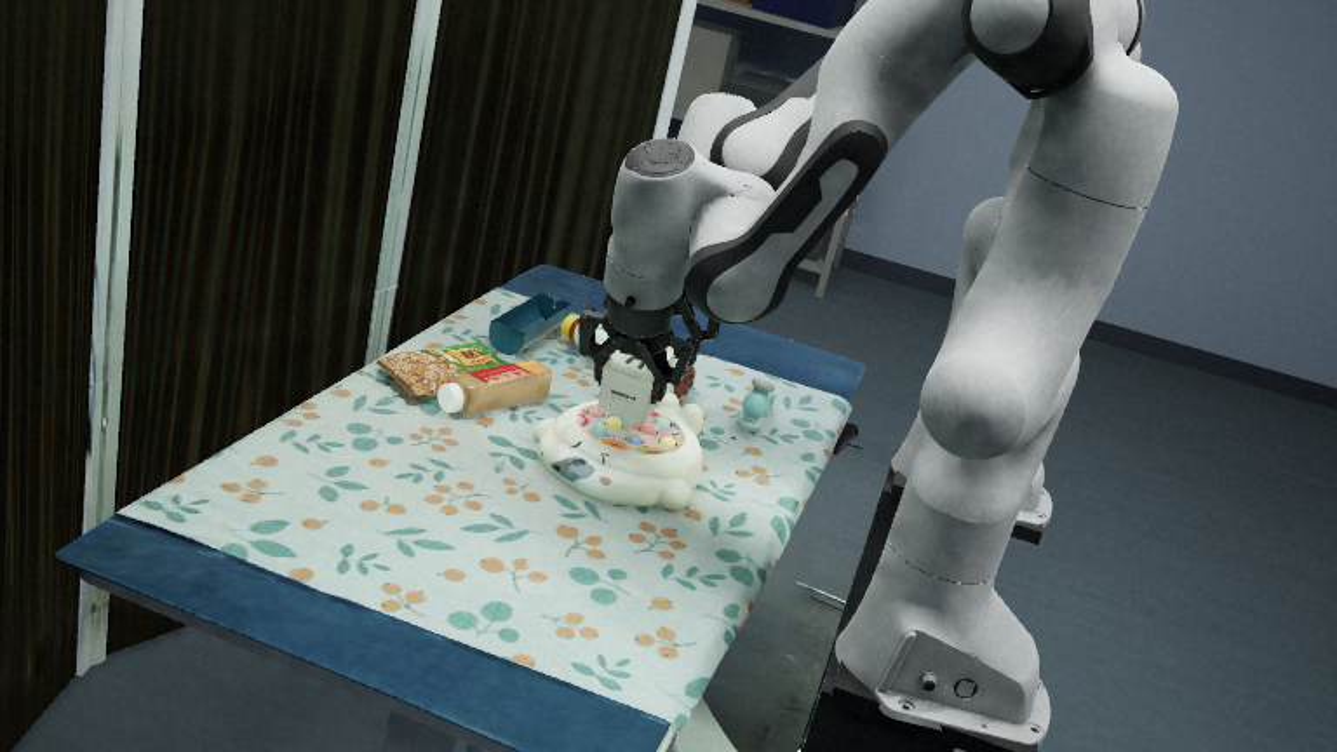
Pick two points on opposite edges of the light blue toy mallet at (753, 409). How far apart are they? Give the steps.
Physical size ≈ 7.4 cm
Opposite edges: (745, 429), (767, 381)
Apparent size = √((767 - 745)² + (429 - 381)²) = 53 px
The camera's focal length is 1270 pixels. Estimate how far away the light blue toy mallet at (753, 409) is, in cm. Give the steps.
Depth = focal length · physical size / apparent size = 1270 · 7.4 / 53 = 177.3 cm
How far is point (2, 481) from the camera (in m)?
1.694
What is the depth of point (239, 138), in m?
1.935
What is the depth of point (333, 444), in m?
1.507
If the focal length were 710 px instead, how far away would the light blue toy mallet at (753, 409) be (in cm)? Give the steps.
Depth = focal length · physical size / apparent size = 710 · 7.4 / 53 = 99.1 cm
